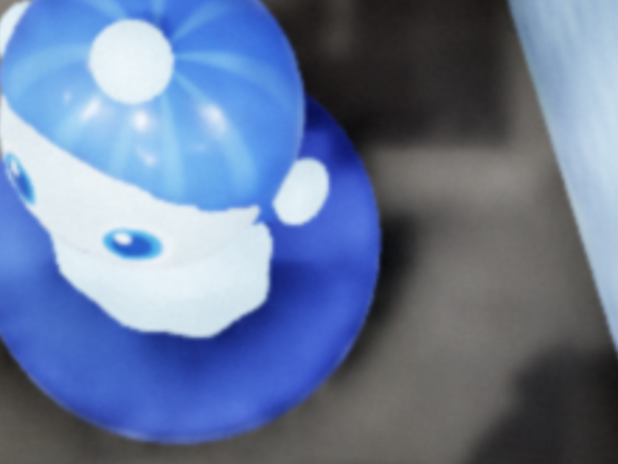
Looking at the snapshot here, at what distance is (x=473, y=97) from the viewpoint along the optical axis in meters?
0.15

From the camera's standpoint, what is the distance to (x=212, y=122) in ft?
0.33

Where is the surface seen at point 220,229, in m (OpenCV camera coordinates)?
(-0.007, 0.000, 0.107)

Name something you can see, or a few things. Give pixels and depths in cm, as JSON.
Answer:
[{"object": "blue hatted figurine", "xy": [200, 285], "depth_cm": 12.7}]

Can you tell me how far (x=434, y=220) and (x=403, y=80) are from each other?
0.02 metres

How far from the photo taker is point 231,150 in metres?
0.10

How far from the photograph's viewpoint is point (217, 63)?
0.329ft

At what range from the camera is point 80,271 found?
5.21 inches

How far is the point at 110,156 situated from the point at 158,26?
1.1cm

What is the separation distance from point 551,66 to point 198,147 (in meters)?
0.06

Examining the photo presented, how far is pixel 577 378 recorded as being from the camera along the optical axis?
0.14 meters

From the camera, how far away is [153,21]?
0.10 metres

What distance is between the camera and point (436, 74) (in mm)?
155

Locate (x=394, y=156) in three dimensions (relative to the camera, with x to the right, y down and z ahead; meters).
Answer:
(0.010, -0.009, 0.151)
